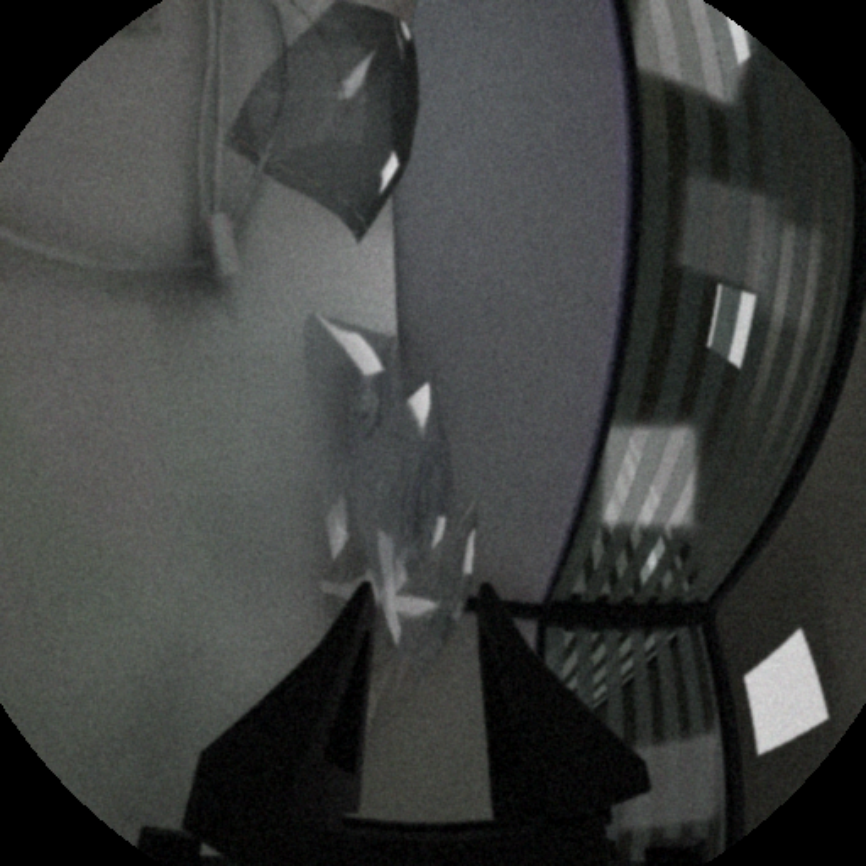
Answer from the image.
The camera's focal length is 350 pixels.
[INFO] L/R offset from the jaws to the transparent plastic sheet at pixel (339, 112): 0.03 meters left
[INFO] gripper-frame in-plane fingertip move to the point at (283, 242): 0.04 meters left, 0.11 meters up
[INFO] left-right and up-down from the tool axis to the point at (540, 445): 0.07 meters right, 0.02 meters down
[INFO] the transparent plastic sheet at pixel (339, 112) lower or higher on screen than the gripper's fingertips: higher
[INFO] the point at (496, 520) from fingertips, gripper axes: 0.05 meters right, 0.09 meters down, 0.13 meters forward
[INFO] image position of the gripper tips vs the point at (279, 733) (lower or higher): higher
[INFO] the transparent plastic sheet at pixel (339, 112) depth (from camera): 0.07 meters
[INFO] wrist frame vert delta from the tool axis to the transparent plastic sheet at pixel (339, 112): 0.15 meters up
